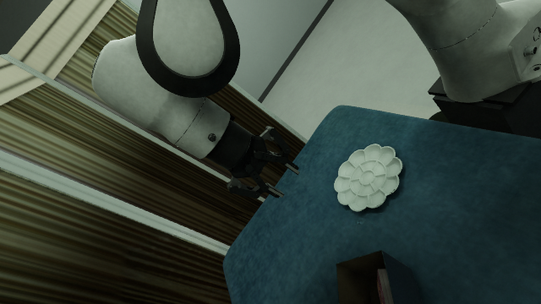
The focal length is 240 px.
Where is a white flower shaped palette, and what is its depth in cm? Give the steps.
Position in the image: (364, 167)
Opposite edges: (341, 204), (394, 151)
Apparent span = sqrt((394 - 341)^2 + (204 - 151)^2) = 75 px
True span ≈ 17.6 cm
Distance from the camera = focal length * true span / apparent span = 240 * 17.6 / 75 = 56.3 cm
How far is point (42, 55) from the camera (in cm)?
100.6
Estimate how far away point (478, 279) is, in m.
0.345
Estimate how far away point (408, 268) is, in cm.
40.7
